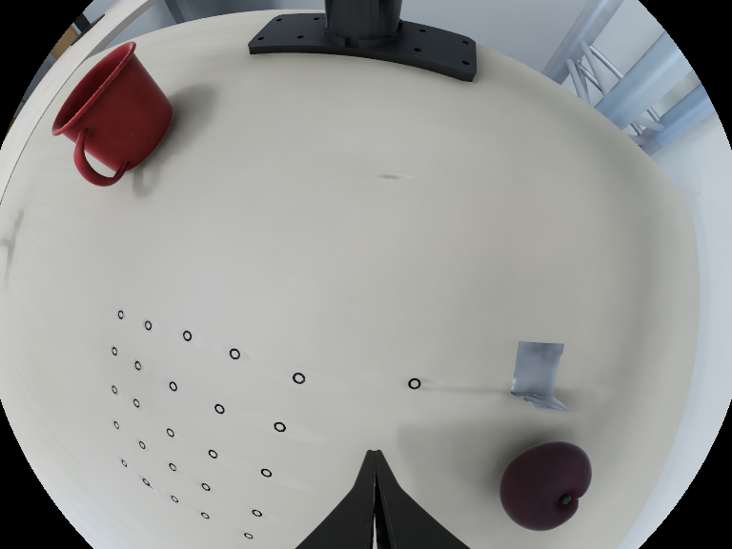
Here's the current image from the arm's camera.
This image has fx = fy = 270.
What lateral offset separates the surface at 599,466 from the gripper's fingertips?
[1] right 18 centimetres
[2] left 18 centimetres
1
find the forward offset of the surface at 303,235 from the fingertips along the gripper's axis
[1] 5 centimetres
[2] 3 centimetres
2
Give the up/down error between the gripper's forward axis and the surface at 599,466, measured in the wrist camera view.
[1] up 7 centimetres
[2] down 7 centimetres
2
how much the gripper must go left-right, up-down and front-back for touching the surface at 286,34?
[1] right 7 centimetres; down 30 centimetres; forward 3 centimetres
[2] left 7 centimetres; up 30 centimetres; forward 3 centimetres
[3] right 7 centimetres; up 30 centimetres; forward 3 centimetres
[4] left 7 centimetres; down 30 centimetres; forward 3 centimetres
2
